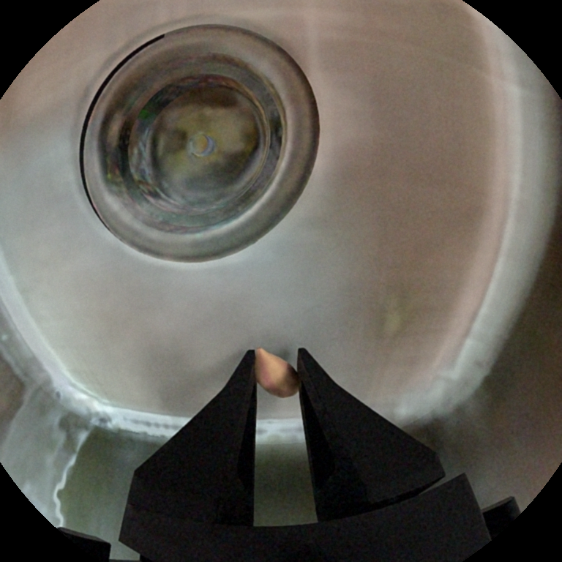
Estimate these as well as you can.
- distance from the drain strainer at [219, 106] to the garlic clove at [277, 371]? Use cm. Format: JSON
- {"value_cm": 13.2}
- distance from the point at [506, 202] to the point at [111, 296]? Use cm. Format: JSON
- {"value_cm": 20.9}
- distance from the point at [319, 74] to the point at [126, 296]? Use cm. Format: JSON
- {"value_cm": 13.3}
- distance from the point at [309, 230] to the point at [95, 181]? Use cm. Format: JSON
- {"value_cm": 10.3}
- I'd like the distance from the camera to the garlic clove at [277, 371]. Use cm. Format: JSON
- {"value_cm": 9.2}
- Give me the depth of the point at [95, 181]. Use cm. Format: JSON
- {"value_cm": 7.6}
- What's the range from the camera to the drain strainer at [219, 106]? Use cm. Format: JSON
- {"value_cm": 9.3}
